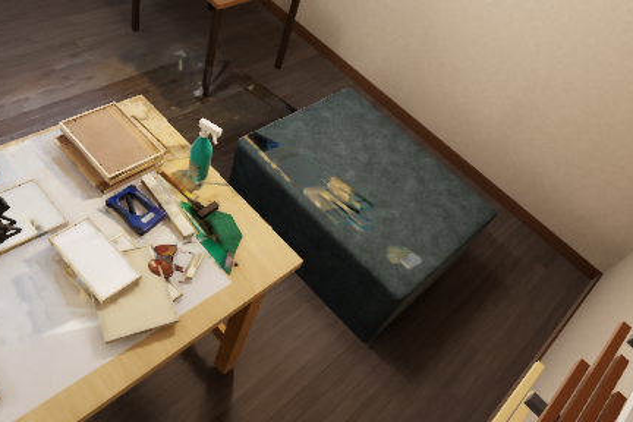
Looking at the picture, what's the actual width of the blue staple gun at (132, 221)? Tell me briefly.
I'd say 0.12 m.
